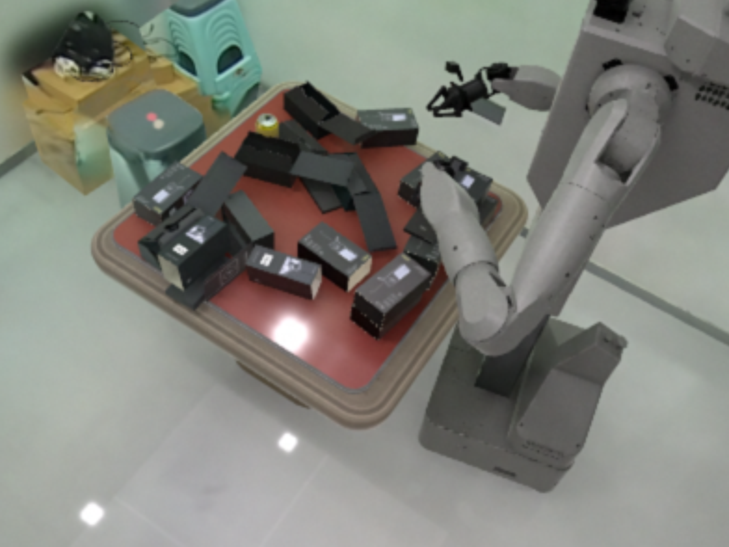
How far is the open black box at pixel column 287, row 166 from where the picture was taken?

2.18 meters

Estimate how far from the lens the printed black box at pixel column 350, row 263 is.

2.02 meters

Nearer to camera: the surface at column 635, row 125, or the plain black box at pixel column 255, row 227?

The surface at column 635, row 125

